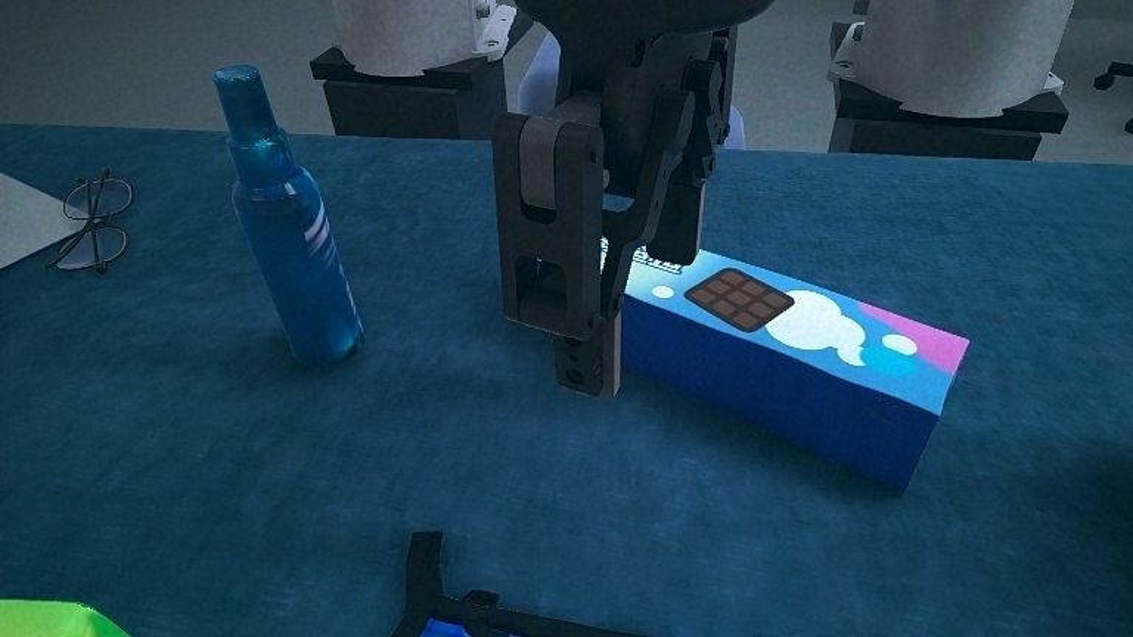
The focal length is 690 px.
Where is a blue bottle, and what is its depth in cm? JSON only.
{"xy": [298, 272], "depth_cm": 32.5}
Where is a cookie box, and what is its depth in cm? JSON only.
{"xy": [702, 333], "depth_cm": 31.3}
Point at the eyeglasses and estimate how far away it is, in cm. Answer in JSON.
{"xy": [98, 246], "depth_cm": 45.8}
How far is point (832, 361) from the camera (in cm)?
28.8
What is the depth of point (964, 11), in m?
0.517
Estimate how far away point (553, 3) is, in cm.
17.1
